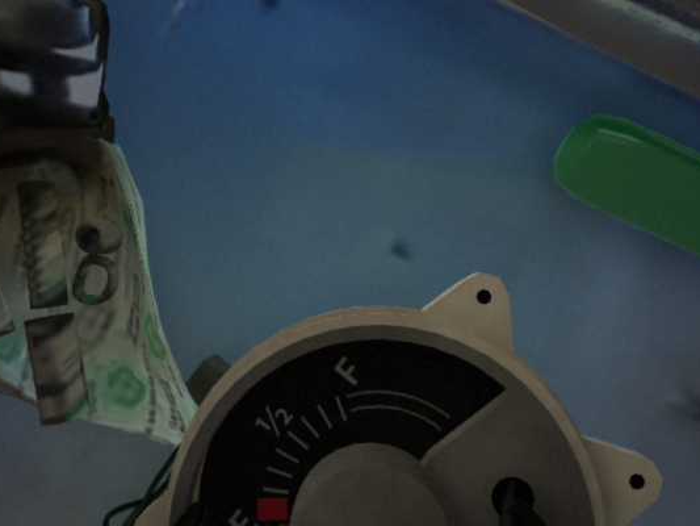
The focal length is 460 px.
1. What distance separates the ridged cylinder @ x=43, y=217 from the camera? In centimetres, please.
About 13.5 centimetres.
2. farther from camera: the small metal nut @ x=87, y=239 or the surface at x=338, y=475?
The small metal nut @ x=87, y=239.
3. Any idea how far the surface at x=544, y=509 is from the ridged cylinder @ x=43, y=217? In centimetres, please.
About 15.2 centimetres.
